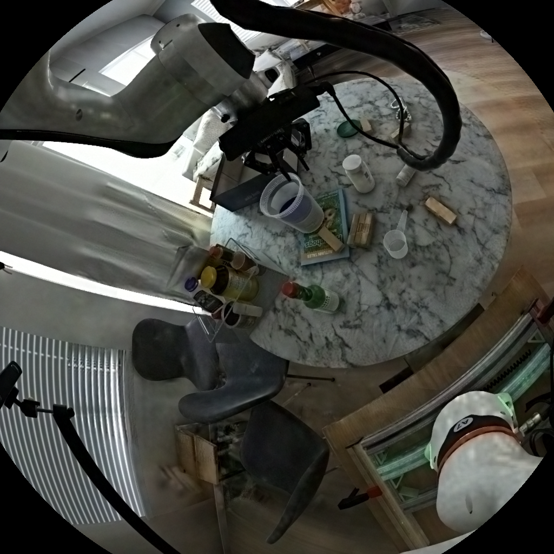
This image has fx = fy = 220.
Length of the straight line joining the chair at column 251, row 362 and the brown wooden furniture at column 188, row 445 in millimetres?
1090 mm.
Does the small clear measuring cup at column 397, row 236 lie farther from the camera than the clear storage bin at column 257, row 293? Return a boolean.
False
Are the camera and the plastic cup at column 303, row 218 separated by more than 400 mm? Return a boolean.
True
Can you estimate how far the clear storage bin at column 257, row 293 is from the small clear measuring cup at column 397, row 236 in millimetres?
350 mm.
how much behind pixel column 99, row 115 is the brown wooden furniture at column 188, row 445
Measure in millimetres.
1166 mm.
